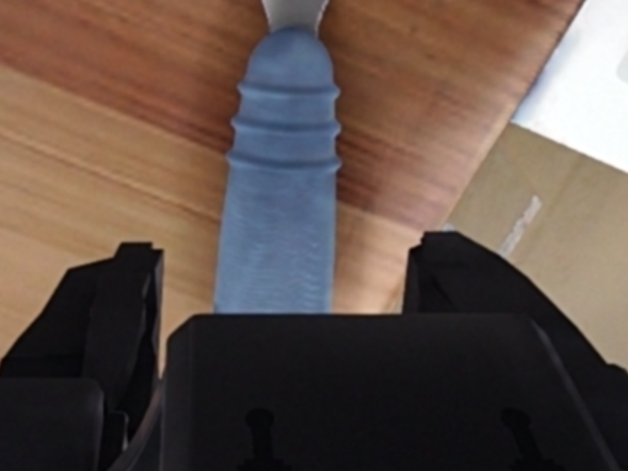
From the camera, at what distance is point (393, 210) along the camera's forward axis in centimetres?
20.2

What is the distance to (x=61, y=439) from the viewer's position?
0.320 feet

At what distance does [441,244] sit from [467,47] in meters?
0.06

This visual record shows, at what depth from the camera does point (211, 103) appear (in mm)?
189

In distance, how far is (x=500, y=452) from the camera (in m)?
0.06

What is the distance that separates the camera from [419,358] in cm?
7.2

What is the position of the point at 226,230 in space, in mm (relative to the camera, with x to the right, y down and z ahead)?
(-15, -1, 183)

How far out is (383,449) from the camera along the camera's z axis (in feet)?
0.21

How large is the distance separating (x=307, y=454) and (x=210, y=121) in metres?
0.13

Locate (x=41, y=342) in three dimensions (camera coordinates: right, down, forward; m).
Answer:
(-0.031, 0.012, 0.117)

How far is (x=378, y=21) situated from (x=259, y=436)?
0.13 meters

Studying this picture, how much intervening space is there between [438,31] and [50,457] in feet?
0.38

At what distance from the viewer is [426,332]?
0.246 feet

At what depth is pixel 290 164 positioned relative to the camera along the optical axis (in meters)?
0.18

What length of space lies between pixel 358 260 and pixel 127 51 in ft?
0.20

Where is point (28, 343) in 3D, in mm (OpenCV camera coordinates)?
(-32, 12, 117)

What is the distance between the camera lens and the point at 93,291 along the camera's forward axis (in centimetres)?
12.9
